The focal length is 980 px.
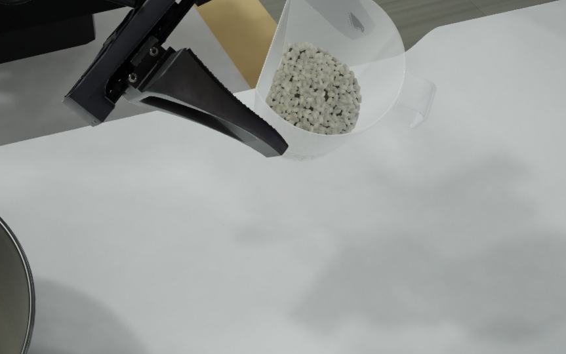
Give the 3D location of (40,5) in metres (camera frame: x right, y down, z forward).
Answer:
(-0.191, -0.135, 0.775)

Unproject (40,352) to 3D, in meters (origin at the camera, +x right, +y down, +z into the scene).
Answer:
(-0.133, 0.097, 0.542)

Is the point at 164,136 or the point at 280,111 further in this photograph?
the point at 164,136

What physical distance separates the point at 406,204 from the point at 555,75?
0.625ft

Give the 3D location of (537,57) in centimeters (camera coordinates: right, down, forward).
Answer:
(19.7, -9.3, 75.7)

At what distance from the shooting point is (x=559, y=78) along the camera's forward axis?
738mm

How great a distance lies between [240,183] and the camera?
64.4cm

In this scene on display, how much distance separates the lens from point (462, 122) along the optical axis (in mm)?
697

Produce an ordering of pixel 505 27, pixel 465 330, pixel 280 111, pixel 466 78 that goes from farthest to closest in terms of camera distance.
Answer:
pixel 505 27
pixel 466 78
pixel 465 330
pixel 280 111

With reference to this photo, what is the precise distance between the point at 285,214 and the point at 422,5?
1.585 m

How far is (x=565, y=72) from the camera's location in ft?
2.440

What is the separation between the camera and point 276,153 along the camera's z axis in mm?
450

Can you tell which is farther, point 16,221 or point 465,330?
point 16,221

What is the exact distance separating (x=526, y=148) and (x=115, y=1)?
363 mm

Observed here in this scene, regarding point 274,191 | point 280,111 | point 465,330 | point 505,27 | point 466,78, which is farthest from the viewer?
point 505,27

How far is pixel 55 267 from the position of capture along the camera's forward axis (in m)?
0.586

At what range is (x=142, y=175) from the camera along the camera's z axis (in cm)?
64.6

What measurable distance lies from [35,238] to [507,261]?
0.954 ft

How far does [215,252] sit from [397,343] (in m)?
0.125

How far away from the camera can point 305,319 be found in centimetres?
56.4

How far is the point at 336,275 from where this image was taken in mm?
589

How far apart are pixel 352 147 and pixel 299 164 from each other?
0.041m

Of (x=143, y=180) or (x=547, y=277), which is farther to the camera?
(x=143, y=180)
